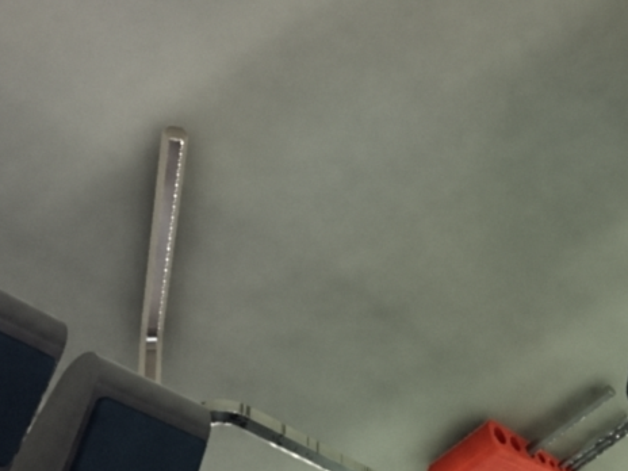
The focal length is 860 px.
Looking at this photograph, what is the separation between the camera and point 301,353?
0.249m

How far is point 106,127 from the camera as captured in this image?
0.195 metres

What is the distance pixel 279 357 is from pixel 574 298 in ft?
0.281

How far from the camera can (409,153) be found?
20.1 centimetres

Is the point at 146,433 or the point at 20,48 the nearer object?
the point at 146,433

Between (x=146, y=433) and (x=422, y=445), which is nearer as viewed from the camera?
(x=146, y=433)

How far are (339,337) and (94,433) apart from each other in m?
0.113

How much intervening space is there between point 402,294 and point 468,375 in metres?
0.043

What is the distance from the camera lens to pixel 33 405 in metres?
0.134

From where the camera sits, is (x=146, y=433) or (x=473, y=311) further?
(x=473, y=311)

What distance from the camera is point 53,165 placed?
0.660 ft

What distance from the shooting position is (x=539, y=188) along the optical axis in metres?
0.209

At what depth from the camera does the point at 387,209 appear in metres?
0.212

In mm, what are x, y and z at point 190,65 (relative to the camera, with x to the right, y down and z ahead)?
(-26, -35, 184)

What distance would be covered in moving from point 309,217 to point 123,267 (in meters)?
0.050

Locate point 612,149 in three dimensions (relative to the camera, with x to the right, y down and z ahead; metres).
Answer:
(0.071, -0.021, 0.201)

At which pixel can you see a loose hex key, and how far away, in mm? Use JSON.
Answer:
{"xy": [172, 160], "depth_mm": 195}

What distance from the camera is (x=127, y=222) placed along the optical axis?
0.213 m
